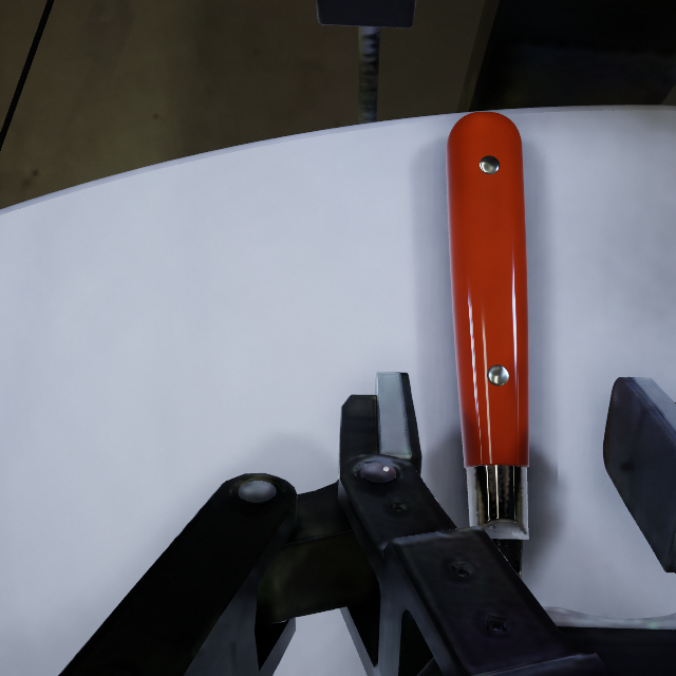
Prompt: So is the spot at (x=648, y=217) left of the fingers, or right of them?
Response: right

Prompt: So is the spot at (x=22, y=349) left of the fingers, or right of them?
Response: left

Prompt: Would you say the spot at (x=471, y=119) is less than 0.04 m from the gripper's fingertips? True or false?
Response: False

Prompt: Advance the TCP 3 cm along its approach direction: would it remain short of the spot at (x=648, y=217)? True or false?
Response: True

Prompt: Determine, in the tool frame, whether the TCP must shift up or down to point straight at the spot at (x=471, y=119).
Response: up

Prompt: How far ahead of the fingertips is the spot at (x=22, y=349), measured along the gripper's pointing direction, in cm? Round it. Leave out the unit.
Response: 2

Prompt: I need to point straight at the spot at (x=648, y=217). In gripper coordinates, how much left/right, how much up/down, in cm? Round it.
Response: right by 4 / up by 3

